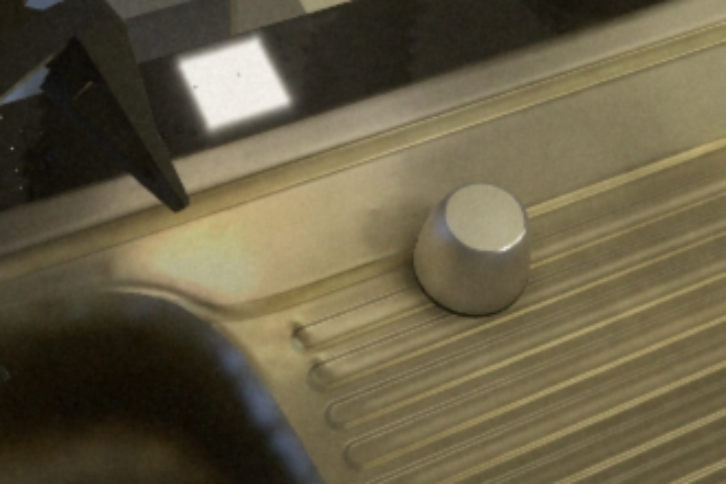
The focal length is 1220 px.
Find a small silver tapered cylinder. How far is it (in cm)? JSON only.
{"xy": [482, 234], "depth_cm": 63.7}
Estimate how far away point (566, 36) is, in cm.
77.7
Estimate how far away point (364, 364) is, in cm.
64.7
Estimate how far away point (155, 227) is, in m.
0.685
